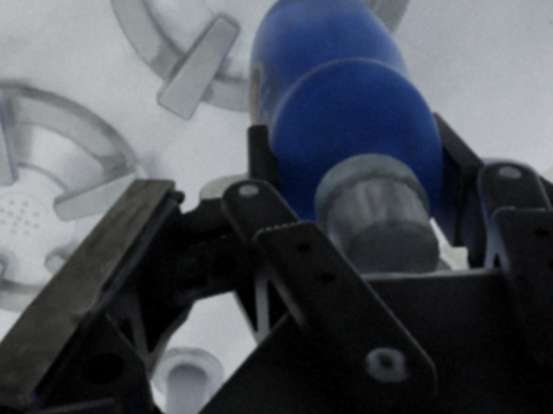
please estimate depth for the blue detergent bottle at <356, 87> The blue detergent bottle at <356, 87> sits about 0.140 m away.
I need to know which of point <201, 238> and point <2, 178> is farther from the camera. Point <2, 178>, I'd say.
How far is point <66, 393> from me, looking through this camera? 0.079 m, roughly.
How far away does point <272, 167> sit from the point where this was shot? Around 0.142 m.
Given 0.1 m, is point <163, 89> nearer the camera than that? No
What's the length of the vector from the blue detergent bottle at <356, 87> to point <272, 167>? About 0.027 m, straight-line.
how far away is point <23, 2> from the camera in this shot 0.250 m, roughly.
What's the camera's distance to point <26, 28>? It's 0.256 m away.
